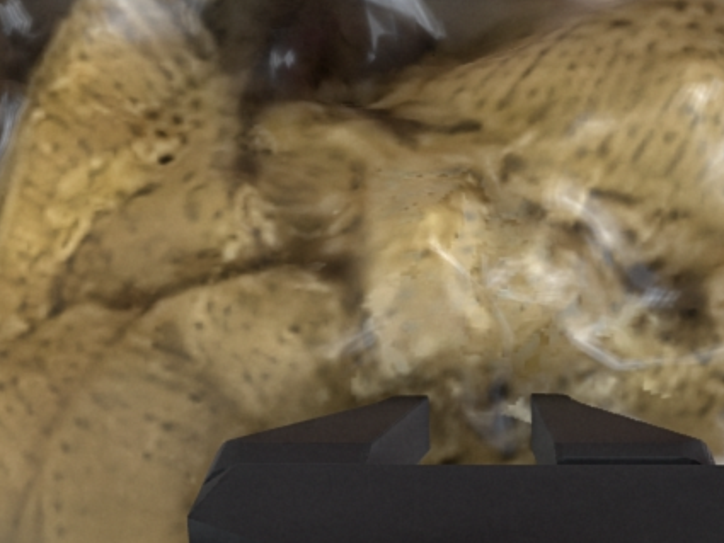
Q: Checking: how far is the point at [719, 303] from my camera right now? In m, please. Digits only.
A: 0.190
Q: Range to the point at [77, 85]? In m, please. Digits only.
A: 0.228
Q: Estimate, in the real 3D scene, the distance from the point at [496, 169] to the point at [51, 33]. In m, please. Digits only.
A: 0.090
